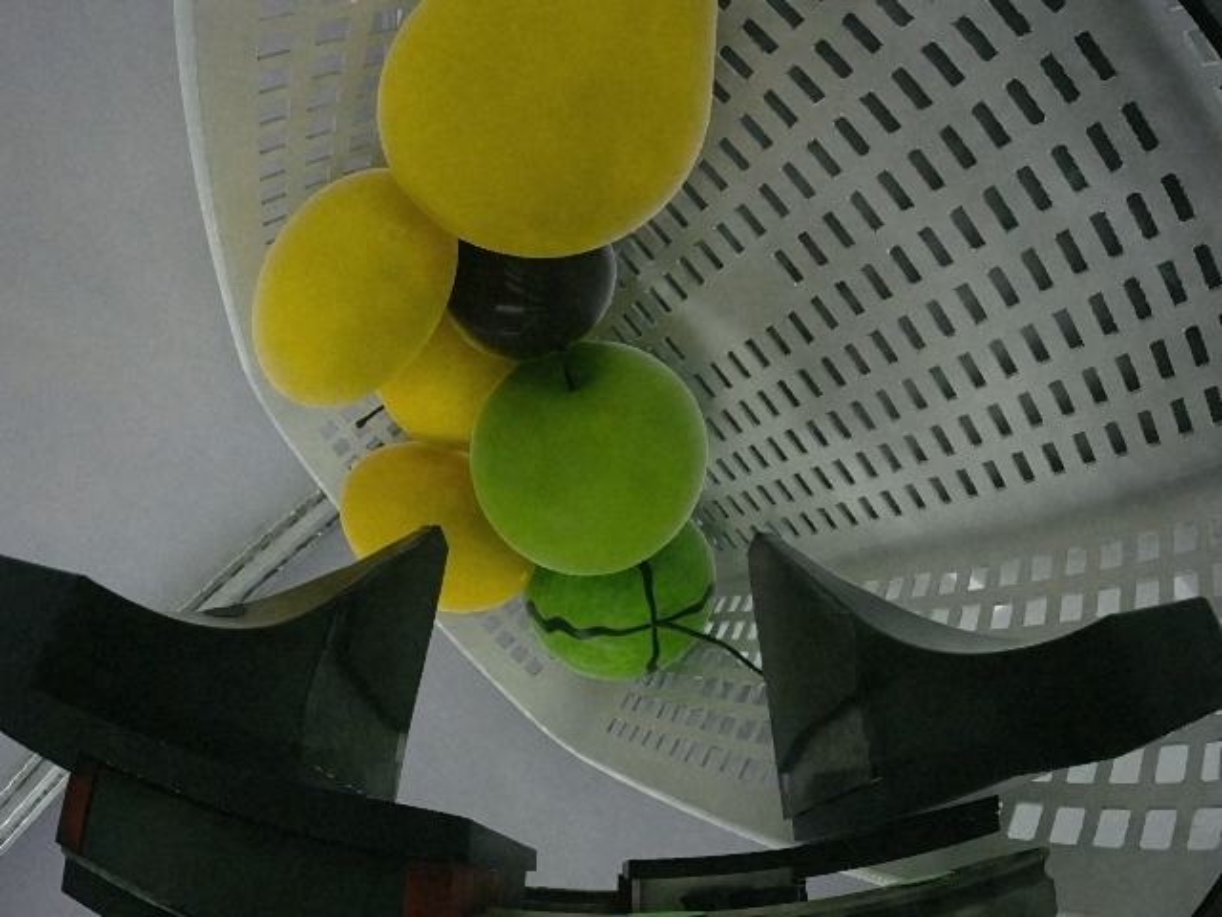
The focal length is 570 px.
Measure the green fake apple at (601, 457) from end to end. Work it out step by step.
Actual size ≈ 7.3 cm
Endpoints: (469, 457), (708, 457)
Size in the image = 708 − 469 = 239 px
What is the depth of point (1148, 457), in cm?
9.7
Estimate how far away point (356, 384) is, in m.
0.13
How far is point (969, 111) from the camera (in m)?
0.09
